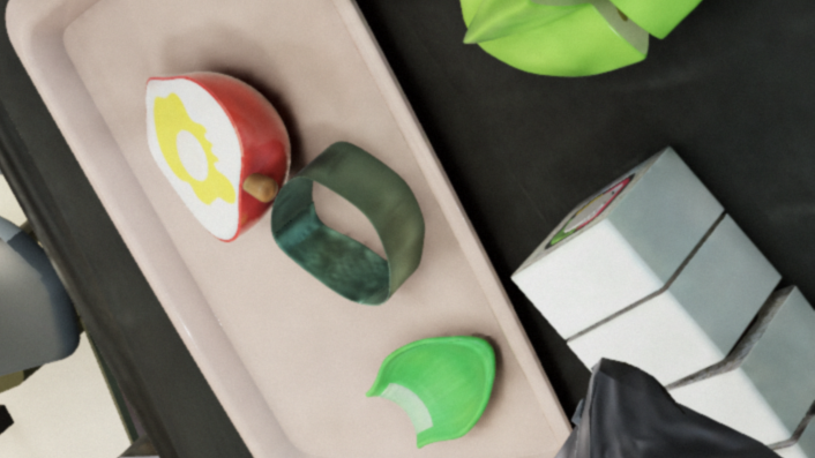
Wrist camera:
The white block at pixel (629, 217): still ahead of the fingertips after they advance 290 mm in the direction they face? No.
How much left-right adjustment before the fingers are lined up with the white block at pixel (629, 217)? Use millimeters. 102 to the right
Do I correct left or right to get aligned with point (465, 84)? right
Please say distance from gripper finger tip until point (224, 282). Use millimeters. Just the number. 403
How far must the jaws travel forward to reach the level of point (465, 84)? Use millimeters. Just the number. 247
